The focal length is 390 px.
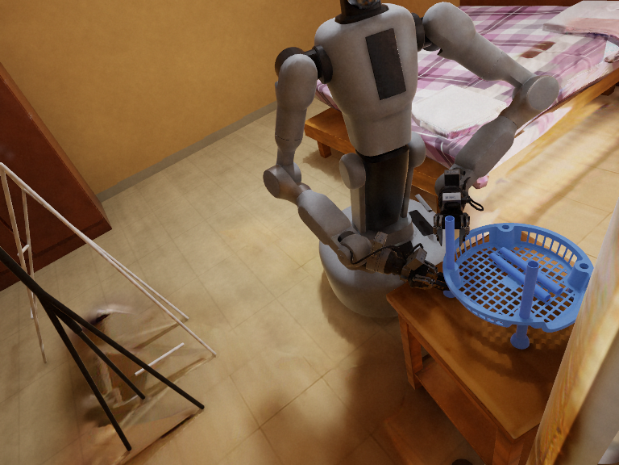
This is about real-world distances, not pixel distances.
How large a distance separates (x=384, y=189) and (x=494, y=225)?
37.9cm

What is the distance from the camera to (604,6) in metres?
2.020

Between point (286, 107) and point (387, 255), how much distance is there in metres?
0.502

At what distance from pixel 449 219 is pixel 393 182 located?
0.414 m

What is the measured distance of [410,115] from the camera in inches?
46.08

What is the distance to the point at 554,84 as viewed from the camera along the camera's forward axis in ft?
3.622

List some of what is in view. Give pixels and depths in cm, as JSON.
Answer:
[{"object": "white clothes airer", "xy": [42, 202], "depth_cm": 132.1}, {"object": "blue tube", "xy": [449, 233], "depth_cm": 94.6}, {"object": "blue round basket tray", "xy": [579, 272], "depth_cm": 93.2}, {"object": "black stand", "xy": [64, 314], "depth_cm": 117.9}, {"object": "pillow", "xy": [607, 14], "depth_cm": 196.0}]

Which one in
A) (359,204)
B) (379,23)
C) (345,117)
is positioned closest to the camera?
(379,23)

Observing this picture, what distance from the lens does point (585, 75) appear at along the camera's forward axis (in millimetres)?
1771

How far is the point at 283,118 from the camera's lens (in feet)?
3.738

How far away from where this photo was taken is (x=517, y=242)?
3.637 ft

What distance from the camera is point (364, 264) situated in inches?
46.47

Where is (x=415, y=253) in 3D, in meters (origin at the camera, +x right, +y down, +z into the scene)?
(0.288, 0.056, 1.067)

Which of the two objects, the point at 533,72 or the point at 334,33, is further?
the point at 533,72

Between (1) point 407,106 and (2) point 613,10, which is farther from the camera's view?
(2) point 613,10

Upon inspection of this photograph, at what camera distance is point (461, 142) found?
1549 mm

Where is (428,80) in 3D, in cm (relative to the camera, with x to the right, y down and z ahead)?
(62.5, -79.9, 206.5)

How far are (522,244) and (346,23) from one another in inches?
30.16
